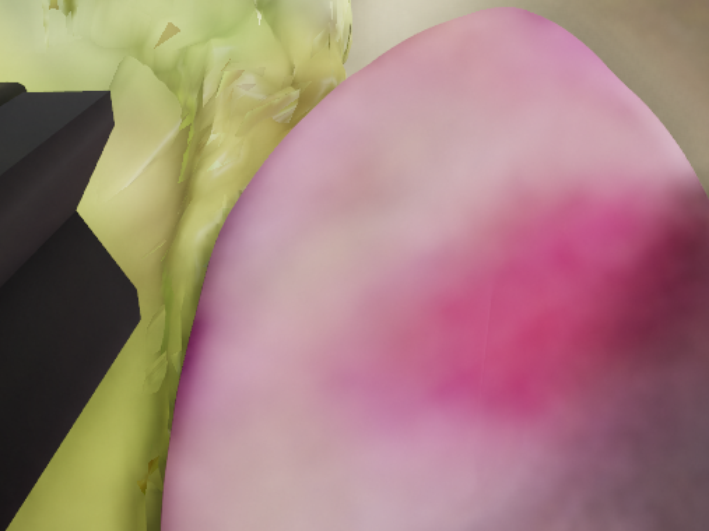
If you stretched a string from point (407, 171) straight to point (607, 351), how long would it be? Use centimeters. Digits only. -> 2.7
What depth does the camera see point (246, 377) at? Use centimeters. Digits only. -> 10.6
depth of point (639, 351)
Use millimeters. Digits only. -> 103
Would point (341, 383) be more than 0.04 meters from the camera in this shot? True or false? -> True
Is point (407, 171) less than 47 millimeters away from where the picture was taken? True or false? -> False
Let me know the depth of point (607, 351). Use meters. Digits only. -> 0.103
